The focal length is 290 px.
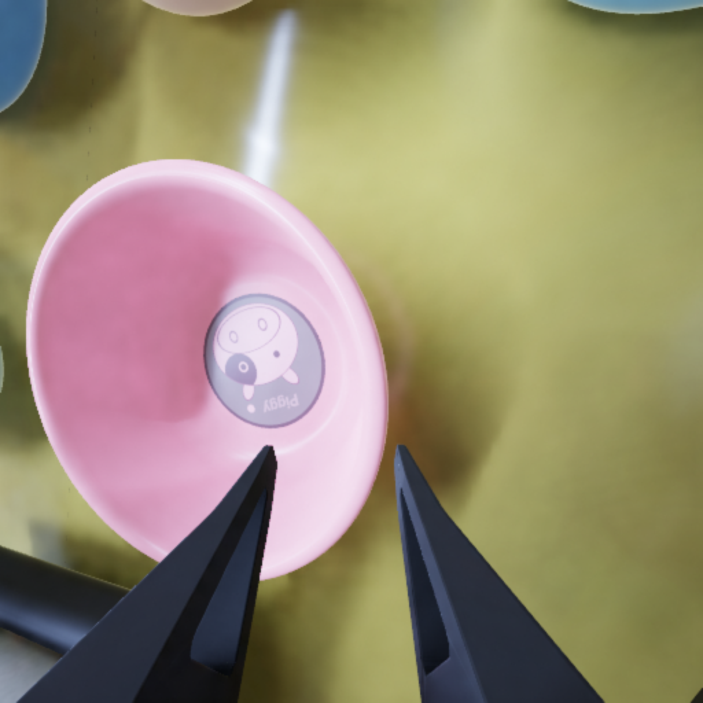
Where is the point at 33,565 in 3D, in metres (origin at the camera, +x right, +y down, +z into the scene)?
(-0.439, 0.295, 0.397)

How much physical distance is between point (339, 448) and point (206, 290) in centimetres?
23.3

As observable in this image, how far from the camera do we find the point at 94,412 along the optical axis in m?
0.288

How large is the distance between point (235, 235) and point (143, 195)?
76 mm

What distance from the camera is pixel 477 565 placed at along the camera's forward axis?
6.6 cm

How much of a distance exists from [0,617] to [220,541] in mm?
548

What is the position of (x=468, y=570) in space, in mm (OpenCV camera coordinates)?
(27, 50, 65)

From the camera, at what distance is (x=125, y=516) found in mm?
263

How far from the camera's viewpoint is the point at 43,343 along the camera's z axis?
0.833 ft

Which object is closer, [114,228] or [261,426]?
[114,228]

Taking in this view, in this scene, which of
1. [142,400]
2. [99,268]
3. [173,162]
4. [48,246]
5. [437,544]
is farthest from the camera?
[142,400]

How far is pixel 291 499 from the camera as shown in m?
0.278

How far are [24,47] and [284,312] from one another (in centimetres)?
40.7

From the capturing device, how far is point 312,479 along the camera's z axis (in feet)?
0.939

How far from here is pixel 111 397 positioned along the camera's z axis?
0.993 feet

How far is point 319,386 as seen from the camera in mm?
315

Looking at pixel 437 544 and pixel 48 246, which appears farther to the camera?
pixel 48 246
